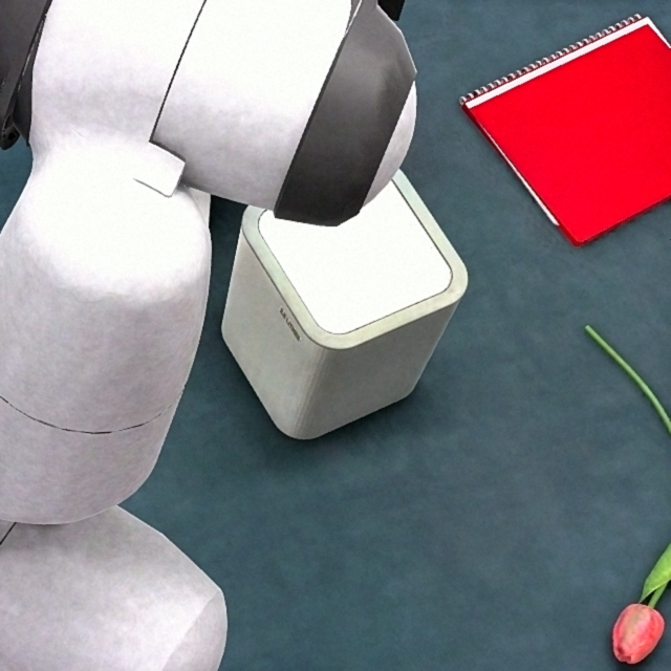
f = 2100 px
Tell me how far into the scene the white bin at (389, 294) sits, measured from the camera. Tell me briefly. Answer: Depth: 1.52 metres.
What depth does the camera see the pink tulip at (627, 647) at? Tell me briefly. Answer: 1.57 metres.
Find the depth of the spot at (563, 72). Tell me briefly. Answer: Close to 1.85 metres.
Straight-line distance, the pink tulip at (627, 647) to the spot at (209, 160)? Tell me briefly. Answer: approx 0.74 metres
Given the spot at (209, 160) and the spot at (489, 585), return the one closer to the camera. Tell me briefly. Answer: The spot at (209, 160) is closer to the camera.
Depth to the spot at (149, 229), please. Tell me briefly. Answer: Estimated at 0.94 metres.
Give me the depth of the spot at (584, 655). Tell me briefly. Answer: Depth: 1.59 metres.
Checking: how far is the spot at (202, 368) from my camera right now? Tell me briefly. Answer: Somewhere near 1.65 metres.
